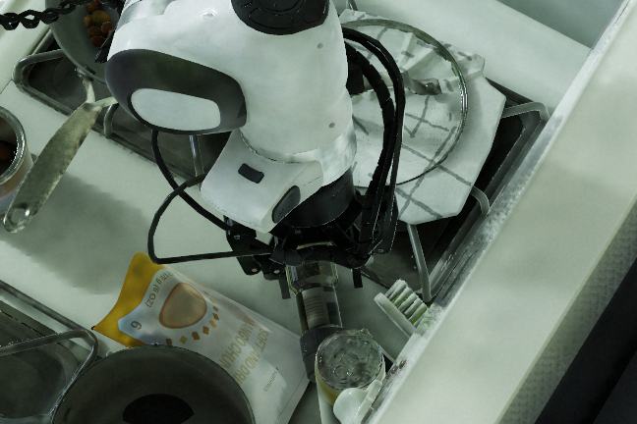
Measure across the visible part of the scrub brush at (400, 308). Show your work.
Real size ≈ 3.0 cm
Endpoints: (390, 318), (417, 295)
Size in the image = sqrt((417 - 390)^2 + (318 - 295)^2) = 35 px
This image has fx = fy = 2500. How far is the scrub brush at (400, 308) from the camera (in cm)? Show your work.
Distance = focal length * real size / size in the image = 2500 * 3.0 / 35 = 214.3 cm
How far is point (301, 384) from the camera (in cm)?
210.9
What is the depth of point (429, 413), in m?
1.813
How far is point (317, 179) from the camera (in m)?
1.907
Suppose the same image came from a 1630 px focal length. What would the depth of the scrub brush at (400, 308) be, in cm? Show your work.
Distance = focal length * real size / size in the image = 1630 * 3.0 / 35 = 139.7 cm
